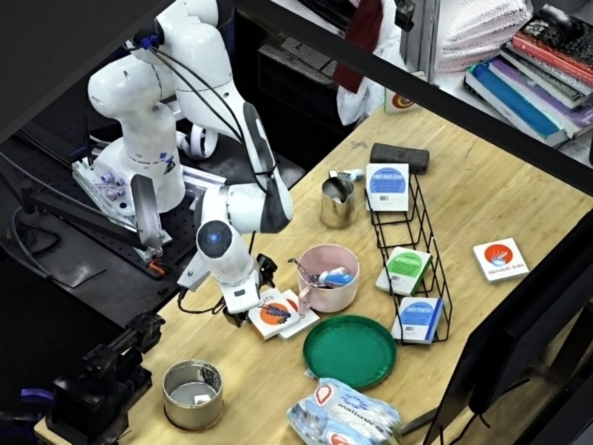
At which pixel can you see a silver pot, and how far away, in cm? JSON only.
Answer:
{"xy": [179, 400], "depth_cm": 416.9}

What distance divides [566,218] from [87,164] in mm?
1036

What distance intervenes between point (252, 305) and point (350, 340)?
0.981 feet

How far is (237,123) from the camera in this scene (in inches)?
152.49

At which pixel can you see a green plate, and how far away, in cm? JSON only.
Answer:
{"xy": [341, 350], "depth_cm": 427.3}

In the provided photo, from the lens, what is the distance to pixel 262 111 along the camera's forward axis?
19.124ft

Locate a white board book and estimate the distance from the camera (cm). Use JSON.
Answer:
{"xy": [403, 277], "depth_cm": 436.6}

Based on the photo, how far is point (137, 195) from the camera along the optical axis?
3.926 m

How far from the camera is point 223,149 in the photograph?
473.7 cm

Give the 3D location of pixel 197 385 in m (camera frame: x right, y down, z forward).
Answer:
(-0.196, 0.320, 4.193)

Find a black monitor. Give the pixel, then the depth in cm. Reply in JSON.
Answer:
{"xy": [518, 325], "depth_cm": 381.0}

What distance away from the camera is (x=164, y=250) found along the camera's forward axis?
451.1 centimetres

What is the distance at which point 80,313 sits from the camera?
5.336m

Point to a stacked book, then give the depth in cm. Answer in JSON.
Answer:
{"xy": [515, 114], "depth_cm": 471.7}

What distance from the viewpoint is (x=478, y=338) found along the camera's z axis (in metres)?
3.737

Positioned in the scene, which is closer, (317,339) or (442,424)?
(442,424)

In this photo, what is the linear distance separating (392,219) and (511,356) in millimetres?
734

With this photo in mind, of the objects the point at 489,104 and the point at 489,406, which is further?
the point at 489,104

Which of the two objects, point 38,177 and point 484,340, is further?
point 38,177

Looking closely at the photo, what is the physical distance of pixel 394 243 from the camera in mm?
4479

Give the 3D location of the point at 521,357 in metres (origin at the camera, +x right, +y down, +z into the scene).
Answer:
(0.419, 0.252, 3.962)

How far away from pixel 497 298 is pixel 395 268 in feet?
0.715
